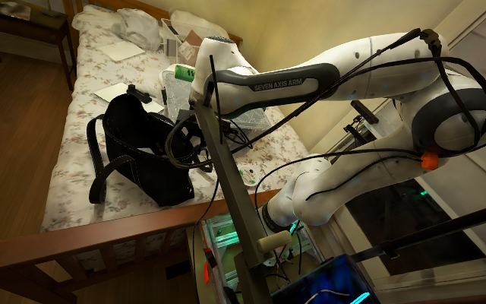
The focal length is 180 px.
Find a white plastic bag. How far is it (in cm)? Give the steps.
Location: (135, 26)
Edge pixels: (120, 32), (158, 27)
Size in pixels = √((158 − 120)² + (32 − 27)²) = 38 px
Physical size ≈ 28.6 cm
Distance = focal length × physical size / size in pixels = 180 × 28.6 / 38 = 135.5 cm
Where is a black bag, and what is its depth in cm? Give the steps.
Location: (121, 132)
Edge pixels: (138, 98), (141, 189)
Size in pixels = √((141 − 138)² + (189 − 98)²) = 91 px
Physical size ≈ 35.0 cm
Distance = focal length × physical size / size in pixels = 180 × 35.0 / 91 = 69.2 cm
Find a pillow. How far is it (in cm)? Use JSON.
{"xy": [102, 22], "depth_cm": 143.0}
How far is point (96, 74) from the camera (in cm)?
109.4
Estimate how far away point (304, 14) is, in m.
1.774
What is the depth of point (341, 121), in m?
1.378
